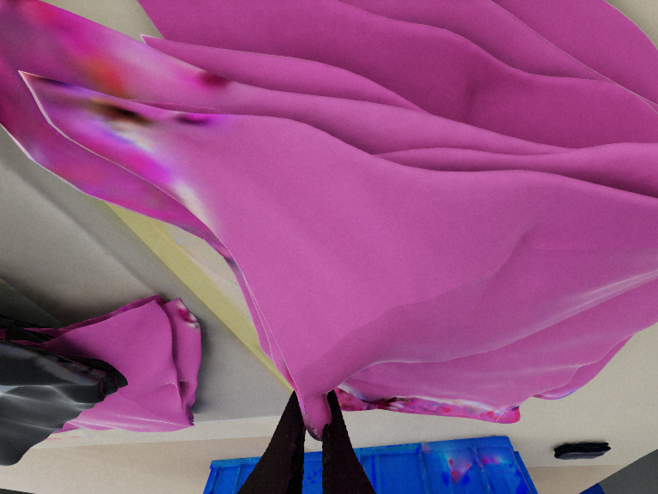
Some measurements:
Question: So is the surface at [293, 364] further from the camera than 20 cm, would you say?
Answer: no

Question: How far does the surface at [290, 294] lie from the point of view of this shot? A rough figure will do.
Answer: ~7 cm

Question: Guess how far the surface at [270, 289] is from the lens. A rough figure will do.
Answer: ~7 cm

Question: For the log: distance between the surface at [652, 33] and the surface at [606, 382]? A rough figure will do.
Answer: ~28 cm

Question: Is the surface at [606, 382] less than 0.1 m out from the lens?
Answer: no

